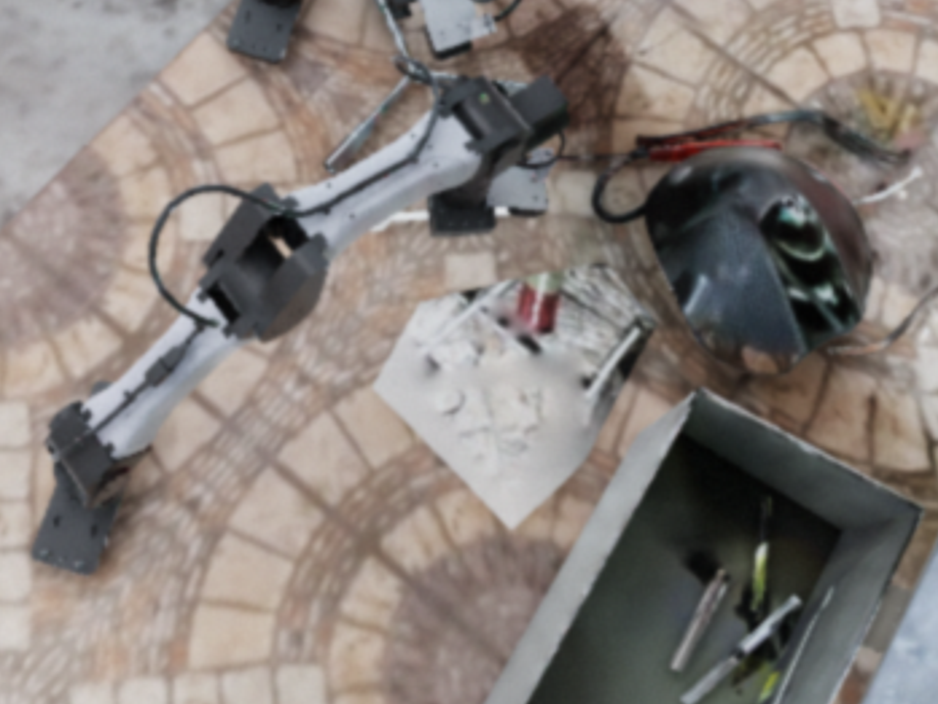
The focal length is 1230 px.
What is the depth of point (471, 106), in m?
1.10
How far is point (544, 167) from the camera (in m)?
1.29
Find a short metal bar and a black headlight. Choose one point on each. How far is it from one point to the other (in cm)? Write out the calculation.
Short metal bar: at (721, 579), depth: about 120.9 cm
Black headlight: at (767, 210), depth: about 129.5 cm
Gap in the image plane: about 37.5 cm
Depth gap = 129.5 - 120.9 = 8.6 cm
Straight-line distance = sqrt(gap in the image plane^2 + depth gap^2) = sqrt(37.5^2 + 8.6^2) = 38.5 cm
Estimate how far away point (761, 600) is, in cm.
121.1
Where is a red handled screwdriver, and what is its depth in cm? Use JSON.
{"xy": [692, 149], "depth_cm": 145.1}
